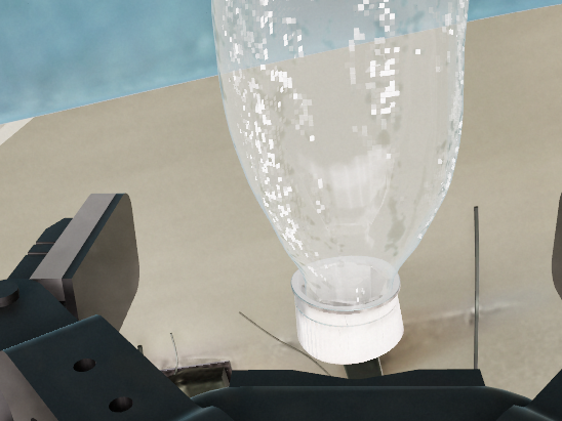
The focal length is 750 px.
Which of the spot at <194, 391> and the spot at <210, 38> is at the front, depth-wise?
spot at <210, 38>
What is the distance between the camera and the spot at <27, 364> (centimetres)? Leave out the unit.
9
What's the camera depth reading for the spot at <99, 49> (centimetres)? Leave out the unit.
23
Distance of the spot at <54, 69> from the lens (centimetres)? Leave out the unit.
23
From this vantage point, how far off is the spot at <167, 54> (centimetres)? Leave out the unit.
23
What depth would a depth sensor at the camera report for the spot at <181, 50> (centimetres)? Leave out the unit.
23
